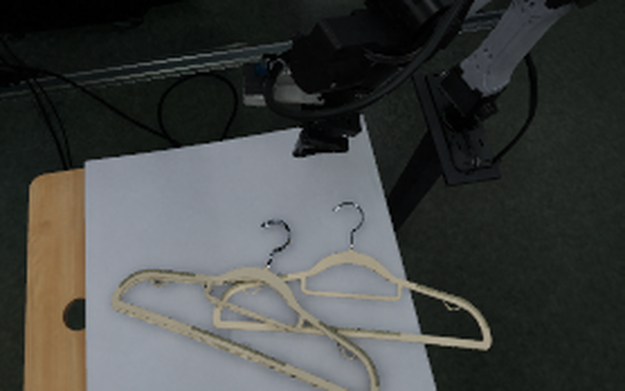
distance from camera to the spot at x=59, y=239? 863 millimeters
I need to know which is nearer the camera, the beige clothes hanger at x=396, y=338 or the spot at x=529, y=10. the spot at x=529, y=10
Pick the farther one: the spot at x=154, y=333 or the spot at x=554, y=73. the spot at x=554, y=73
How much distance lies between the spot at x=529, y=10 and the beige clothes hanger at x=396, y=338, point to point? 496 millimeters
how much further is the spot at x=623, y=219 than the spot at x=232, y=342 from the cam 859 millimeters
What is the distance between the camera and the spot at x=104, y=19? 1652 millimeters
